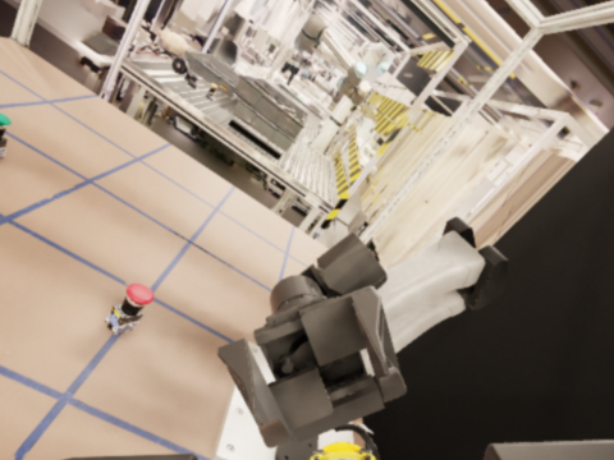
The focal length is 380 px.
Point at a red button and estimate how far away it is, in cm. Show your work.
Pixel: (138, 293)
Endpoints: (112, 332), (146, 286)
Apparent size = sqrt((146 - 112)^2 + (332 - 286)^2) = 57 px
Real size ≈ 8.7 cm
Distance from the camera = focal length * real size / apparent size = 380 * 8.7 / 57 = 58.0 cm
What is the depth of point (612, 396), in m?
0.824
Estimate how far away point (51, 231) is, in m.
0.643
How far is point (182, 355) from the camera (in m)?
0.617
